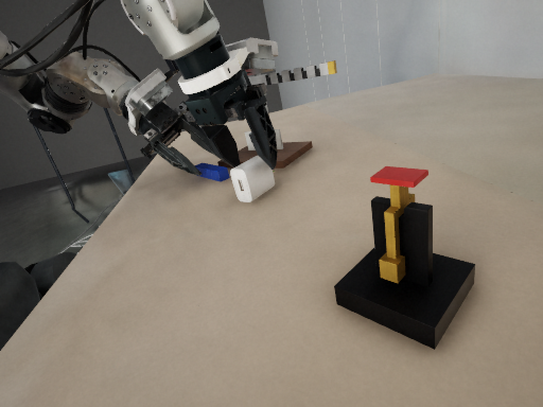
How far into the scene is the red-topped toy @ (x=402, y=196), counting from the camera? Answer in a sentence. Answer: The red-topped toy @ (x=402, y=196) lies at roughly 16.0 cm from the camera.
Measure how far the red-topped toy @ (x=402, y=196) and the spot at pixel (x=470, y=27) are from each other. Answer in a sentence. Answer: Measured point to point, the red-topped toy @ (x=402, y=196) and the spot at pixel (x=470, y=27) are 94.1 cm apart.
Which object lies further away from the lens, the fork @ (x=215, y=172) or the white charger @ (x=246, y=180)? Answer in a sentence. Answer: Given the fork @ (x=215, y=172) and the white charger @ (x=246, y=180), the farther one from the lens is the fork.
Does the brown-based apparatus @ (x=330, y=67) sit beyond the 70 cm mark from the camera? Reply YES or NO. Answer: NO
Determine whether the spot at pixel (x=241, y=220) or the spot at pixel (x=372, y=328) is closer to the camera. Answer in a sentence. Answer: When the spot at pixel (x=241, y=220) and the spot at pixel (x=372, y=328) are compared by distance to the camera, the closer is the spot at pixel (x=372, y=328).
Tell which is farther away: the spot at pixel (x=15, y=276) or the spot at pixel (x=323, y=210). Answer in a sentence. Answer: Between the spot at pixel (x=15, y=276) and the spot at pixel (x=323, y=210), the object deeper in the scene is the spot at pixel (x=15, y=276).
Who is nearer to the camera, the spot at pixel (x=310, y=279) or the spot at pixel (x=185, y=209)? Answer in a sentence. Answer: Weighing the spot at pixel (x=310, y=279) against the spot at pixel (x=185, y=209) for camera distance, the nearer is the spot at pixel (x=310, y=279).
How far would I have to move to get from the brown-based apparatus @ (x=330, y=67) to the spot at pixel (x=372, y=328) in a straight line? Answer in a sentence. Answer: In the real scene, the brown-based apparatus @ (x=330, y=67) and the spot at pixel (x=372, y=328) are separated by 30.7 cm, point to point.
